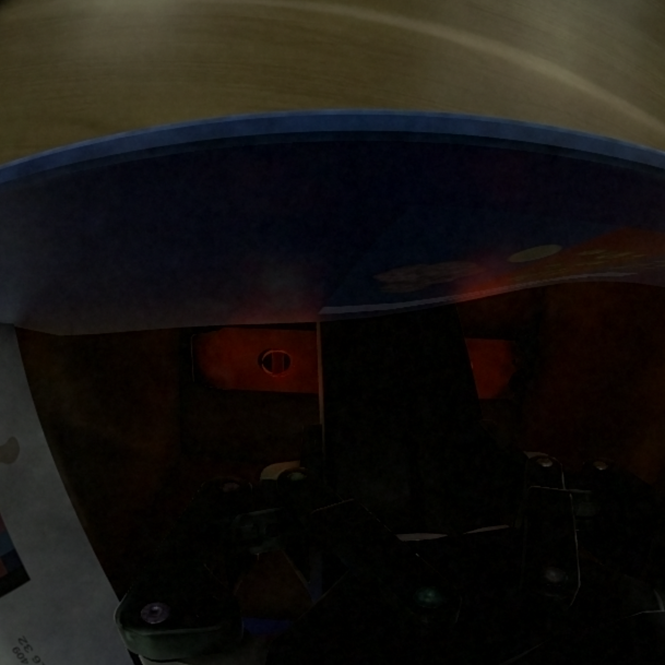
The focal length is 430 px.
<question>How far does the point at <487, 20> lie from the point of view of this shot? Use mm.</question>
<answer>224</answer>
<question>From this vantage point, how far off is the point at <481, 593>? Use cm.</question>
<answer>7.0</answer>
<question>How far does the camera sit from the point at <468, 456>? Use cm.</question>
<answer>15.7</answer>
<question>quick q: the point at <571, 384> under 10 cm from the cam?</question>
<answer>No.</answer>
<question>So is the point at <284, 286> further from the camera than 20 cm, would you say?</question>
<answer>No.</answer>
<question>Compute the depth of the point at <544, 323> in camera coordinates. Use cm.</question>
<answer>26.0</answer>
